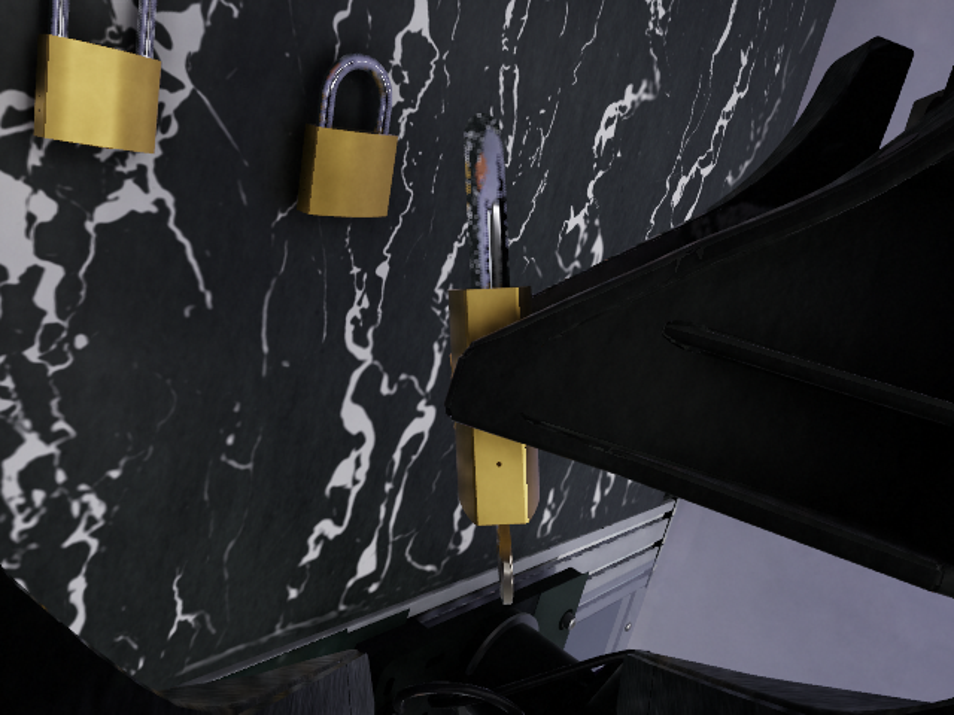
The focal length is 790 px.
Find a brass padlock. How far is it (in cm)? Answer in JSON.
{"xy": [328, 180], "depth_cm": 27.5}
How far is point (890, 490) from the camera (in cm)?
12.2
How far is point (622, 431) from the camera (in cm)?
12.2
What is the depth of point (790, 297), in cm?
12.0
